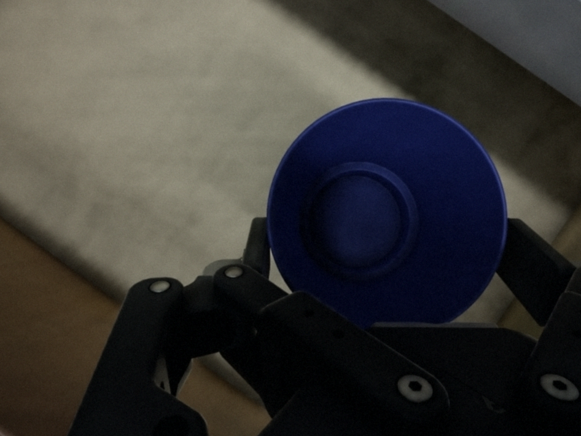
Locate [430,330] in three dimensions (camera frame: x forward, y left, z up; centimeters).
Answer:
(9.5, -3.2, -2.6)

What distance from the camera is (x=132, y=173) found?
0.25 metres

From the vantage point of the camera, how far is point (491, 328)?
96mm

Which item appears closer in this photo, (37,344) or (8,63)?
(37,344)

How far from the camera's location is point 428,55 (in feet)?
0.81

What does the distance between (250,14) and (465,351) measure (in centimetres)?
22.8

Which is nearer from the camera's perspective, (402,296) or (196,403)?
(402,296)

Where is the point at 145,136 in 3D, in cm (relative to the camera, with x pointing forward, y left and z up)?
(24.8, 8.6, 4.8)

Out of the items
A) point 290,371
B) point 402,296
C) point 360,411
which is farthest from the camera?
point 402,296

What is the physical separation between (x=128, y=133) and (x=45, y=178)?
5.5 centimetres

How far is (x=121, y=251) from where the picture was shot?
0.25m

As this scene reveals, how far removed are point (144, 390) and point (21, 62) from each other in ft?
0.82

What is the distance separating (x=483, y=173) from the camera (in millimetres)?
139

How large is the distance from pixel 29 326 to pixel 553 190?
278 millimetres

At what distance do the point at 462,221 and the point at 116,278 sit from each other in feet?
0.63

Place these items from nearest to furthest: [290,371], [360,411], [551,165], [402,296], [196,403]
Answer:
1. [360,411]
2. [290,371]
3. [402,296]
4. [196,403]
5. [551,165]

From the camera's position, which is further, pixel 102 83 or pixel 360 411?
pixel 102 83

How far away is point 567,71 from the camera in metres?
0.11

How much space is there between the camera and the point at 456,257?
0.510ft

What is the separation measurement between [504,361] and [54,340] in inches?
6.61

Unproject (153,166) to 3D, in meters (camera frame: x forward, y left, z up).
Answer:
(0.247, 0.081, 0.030)

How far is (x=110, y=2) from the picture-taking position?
25.0 cm

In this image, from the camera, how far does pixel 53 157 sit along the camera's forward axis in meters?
0.25
